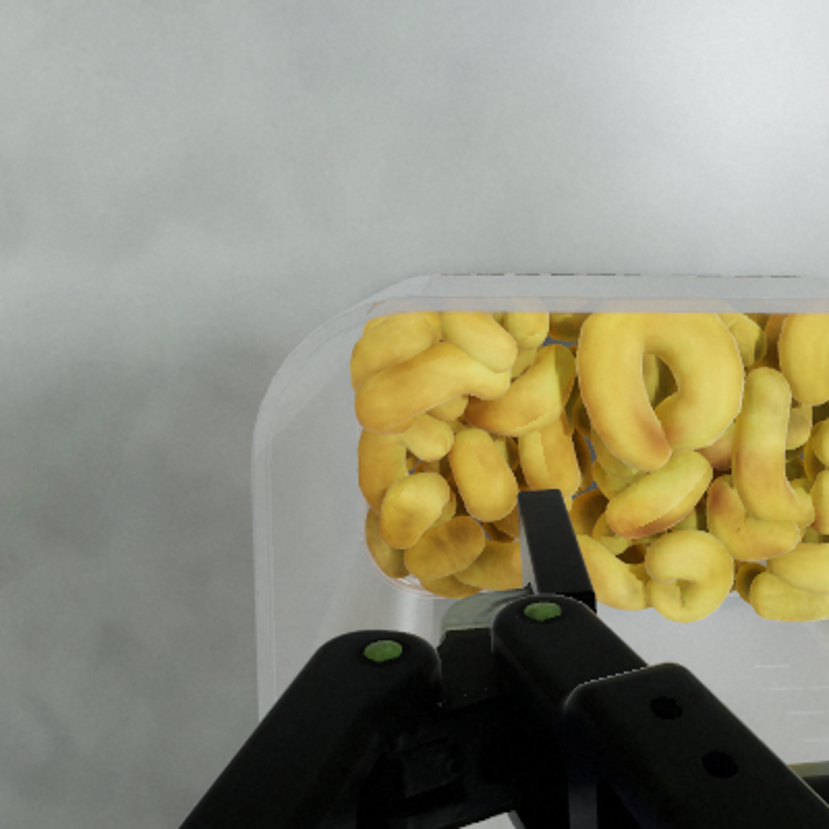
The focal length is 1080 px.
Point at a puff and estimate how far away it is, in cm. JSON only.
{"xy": [687, 355], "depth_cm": 25.4}
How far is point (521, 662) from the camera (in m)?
0.114
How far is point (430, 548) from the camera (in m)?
0.288
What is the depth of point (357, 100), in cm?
29.9
